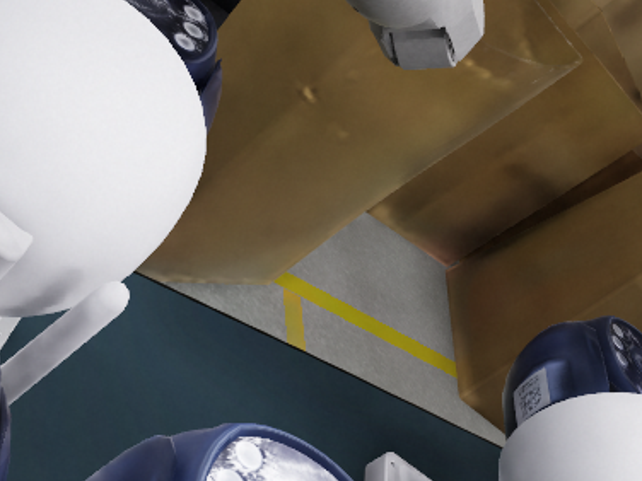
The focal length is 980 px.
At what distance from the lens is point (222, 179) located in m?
1.62

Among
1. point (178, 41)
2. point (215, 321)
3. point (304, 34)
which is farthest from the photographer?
point (304, 34)

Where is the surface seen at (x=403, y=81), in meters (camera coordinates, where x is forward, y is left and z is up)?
(1.498, -0.128, 0.247)

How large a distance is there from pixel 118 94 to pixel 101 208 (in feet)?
0.12

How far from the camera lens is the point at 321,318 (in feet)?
7.15

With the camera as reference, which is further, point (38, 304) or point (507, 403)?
point (507, 403)

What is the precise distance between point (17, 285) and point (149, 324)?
237mm

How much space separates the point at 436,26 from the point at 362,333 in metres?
1.40

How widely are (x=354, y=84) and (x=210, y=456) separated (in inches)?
50.00

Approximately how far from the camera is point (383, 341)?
7.590 ft

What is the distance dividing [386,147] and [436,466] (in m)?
1.02

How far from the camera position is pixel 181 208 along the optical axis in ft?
1.13

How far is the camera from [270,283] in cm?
210.6

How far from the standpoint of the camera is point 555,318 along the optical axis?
2.30 meters

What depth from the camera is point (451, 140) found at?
5.612 ft

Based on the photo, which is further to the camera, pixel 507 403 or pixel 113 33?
pixel 507 403

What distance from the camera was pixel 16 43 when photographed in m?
0.29

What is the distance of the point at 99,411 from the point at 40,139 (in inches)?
8.95

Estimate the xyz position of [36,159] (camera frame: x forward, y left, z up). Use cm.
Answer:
(28.2, 8.2, 2.3)

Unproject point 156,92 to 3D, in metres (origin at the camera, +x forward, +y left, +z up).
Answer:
(0.313, 0.053, 0.048)

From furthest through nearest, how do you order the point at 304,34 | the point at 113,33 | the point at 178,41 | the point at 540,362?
1. the point at 304,34
2. the point at 540,362
3. the point at 178,41
4. the point at 113,33

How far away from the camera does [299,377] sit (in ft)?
2.00
